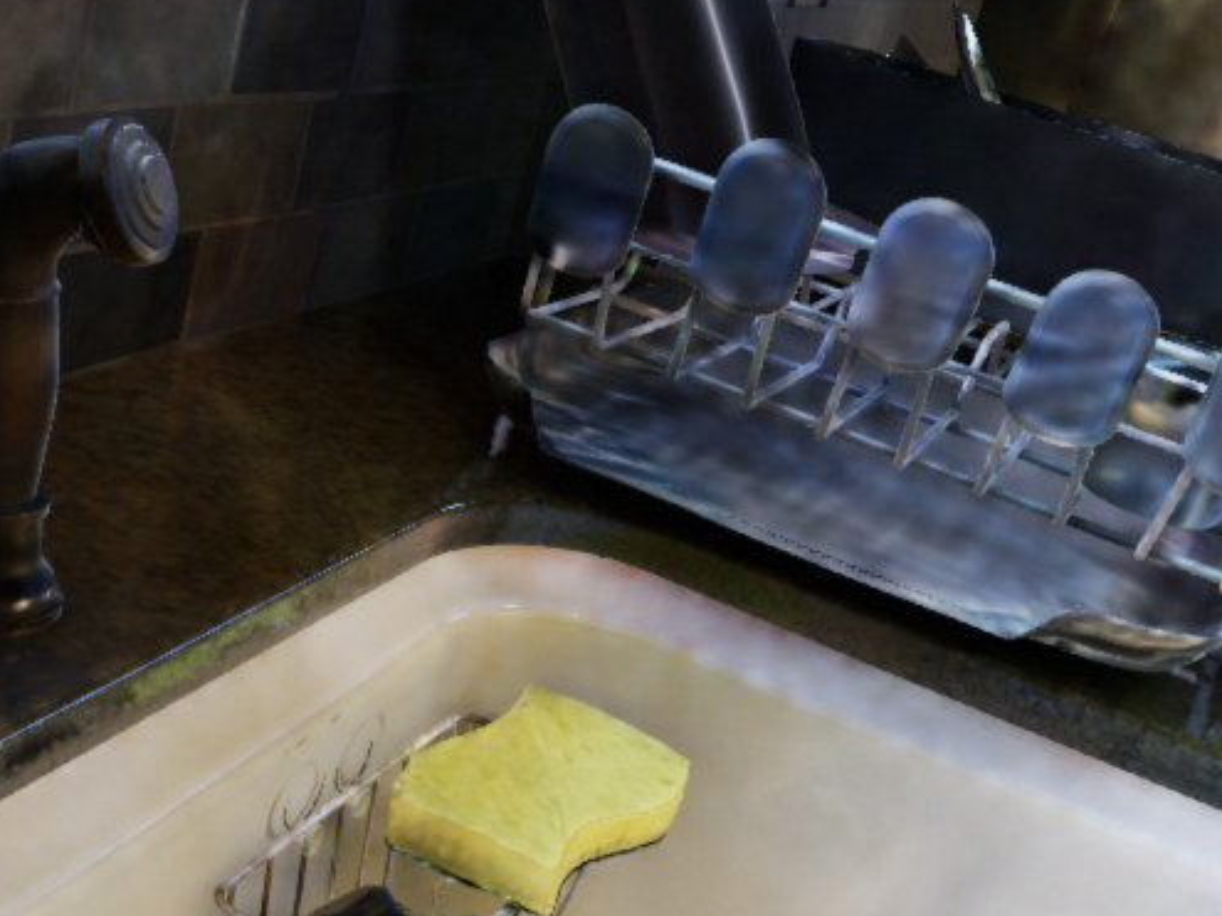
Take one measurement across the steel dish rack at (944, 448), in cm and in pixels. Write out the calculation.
Real size ≈ 13.1 cm
Edges: (879, 589), (974, 215)
Size in pixels = √((974 - 879)² + (589 - 215)²) = 386 px
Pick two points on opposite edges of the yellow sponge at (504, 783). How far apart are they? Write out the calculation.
Real size ≈ 8.2 cm
Edges: (427, 749), (642, 846)
Size in pixels = √((642 - 427)² + (846 - 749)²) = 236 px
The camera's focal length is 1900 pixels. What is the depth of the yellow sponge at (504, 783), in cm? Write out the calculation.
Depth = focal length · real size / size in pixels = 1900 · 8.2 / 236 = 66.0 cm
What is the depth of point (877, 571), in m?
0.68
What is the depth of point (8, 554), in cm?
49.2
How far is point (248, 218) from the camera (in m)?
0.76
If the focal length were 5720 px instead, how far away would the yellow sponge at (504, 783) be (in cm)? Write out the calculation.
Depth = focal length · real size / size in pixels = 5720 · 8.2 / 236 = 198.7 cm
